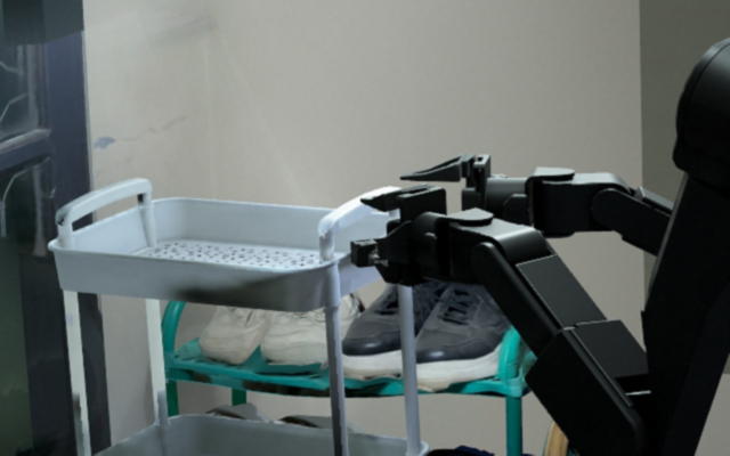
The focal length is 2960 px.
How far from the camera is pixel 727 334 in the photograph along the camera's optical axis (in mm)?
2983

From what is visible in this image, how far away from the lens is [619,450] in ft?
9.838

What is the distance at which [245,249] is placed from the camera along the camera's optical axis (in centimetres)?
363.3

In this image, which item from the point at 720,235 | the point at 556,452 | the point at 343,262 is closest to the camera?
the point at 720,235

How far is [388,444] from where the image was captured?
11.874 ft

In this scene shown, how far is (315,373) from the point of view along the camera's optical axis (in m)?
4.076

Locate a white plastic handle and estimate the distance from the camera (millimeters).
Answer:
(326, 239), 3325 millimeters

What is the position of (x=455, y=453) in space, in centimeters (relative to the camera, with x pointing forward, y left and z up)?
(404.3, -12.4, -30.8)

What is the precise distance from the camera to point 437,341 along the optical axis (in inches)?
154.06

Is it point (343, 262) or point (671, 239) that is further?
point (343, 262)

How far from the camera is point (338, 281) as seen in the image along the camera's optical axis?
3.342 m

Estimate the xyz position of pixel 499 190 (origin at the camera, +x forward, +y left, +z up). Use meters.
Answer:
(3.391, -0.153, 0.042)

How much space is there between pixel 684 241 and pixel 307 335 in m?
1.149

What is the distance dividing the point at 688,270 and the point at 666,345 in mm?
82

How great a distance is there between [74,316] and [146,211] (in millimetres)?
190

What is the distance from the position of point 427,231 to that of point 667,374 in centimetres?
38.0

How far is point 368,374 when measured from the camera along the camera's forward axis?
3945mm

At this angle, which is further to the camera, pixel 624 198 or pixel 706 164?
pixel 624 198
